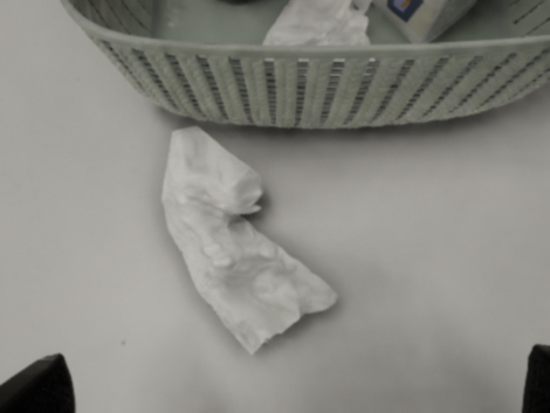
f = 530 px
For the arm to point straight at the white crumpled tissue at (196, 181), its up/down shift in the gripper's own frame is 2.1cm up.
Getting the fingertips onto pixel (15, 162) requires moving 13.3cm left, 2.1cm up and 14.9cm forward.
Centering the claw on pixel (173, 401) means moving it 4.7cm left and 7.3cm down.
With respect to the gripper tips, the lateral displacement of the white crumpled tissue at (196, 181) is 3.7cm left.
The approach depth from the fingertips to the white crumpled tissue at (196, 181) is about 11.0cm.
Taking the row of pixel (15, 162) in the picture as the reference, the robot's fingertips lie below it.
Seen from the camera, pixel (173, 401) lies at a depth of 23.0cm.
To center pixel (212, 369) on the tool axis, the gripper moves 3.0cm left and 6.1cm down.
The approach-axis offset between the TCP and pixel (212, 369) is 9.9cm.
